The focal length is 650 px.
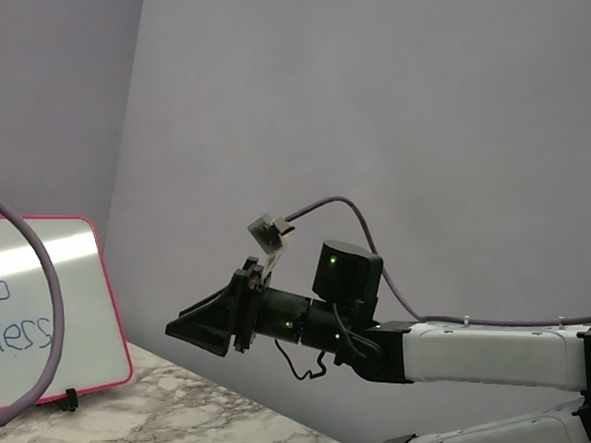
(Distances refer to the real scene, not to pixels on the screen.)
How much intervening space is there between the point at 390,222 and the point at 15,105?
65.4 centimetres

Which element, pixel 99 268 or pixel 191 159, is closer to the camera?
pixel 99 268

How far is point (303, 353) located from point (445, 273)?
29.3 cm

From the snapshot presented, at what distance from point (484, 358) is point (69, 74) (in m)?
0.881

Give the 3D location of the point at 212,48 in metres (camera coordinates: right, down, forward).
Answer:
(-0.153, -0.318, 1.201)

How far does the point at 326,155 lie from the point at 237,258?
0.259 metres

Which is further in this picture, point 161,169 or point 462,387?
point 161,169

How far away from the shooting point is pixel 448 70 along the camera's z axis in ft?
3.289

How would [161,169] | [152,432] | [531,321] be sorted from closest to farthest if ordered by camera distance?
[531,321] < [152,432] < [161,169]

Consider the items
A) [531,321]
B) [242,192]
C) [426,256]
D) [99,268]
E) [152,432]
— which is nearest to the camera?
[531,321]

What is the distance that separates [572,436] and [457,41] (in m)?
0.612

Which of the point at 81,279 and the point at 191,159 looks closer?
the point at 81,279

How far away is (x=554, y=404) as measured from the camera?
0.949 meters

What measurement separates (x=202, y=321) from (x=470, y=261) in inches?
17.77

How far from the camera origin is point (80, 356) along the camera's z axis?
1006mm

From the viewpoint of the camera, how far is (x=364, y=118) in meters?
1.072

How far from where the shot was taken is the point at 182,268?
1.262m

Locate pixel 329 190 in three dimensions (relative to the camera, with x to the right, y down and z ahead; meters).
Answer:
(0.057, -0.053, 1.108)

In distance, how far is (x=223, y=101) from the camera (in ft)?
3.927

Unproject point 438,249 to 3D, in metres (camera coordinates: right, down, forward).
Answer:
(0.224, 0.044, 1.021)

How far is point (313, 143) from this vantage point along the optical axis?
43.98 inches

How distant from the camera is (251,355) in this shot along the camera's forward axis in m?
1.194

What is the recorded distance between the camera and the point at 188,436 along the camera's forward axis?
3.203ft
